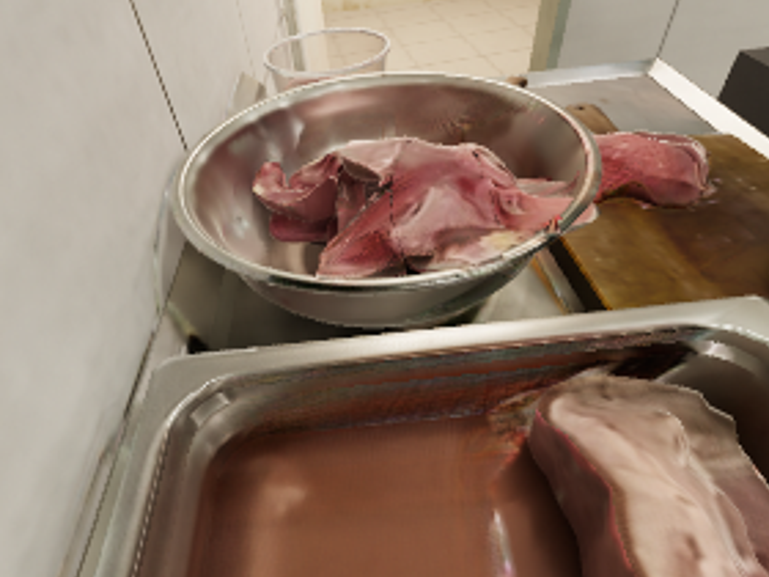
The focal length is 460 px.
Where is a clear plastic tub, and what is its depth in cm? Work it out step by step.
Pixel: (358, 50)
Edge pixels: (266, 68), (389, 42)
Size in the image = √((389 - 266)² + (68 - 42)²) = 126 px
Actual size ≈ 15.0 cm
Distance from the camera = focal length × actual size / size in the image = 460 × 15.0 / 126 = 54.8 cm
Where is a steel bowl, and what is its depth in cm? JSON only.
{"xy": [352, 111], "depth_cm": 49.3}
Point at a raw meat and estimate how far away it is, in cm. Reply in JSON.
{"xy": [369, 234], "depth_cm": 30.2}
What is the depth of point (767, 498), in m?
0.202
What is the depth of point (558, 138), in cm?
38.5
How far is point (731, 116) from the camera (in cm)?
54.3
